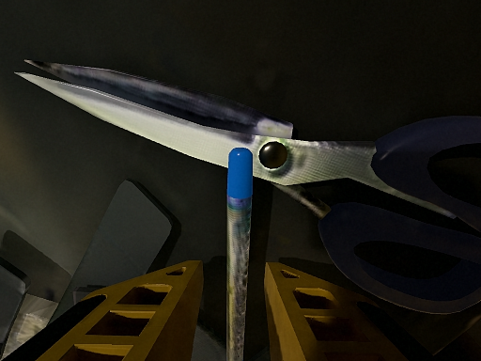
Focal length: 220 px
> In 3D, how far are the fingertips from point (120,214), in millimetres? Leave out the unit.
50
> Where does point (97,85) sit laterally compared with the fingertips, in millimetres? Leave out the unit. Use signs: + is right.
-42
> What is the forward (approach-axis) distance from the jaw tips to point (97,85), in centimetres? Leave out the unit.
0.6
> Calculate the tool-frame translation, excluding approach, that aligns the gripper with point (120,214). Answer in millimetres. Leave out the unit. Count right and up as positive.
-44, 24
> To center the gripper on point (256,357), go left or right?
right
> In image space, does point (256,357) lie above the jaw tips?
no
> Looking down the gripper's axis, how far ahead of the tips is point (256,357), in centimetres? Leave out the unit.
0.7
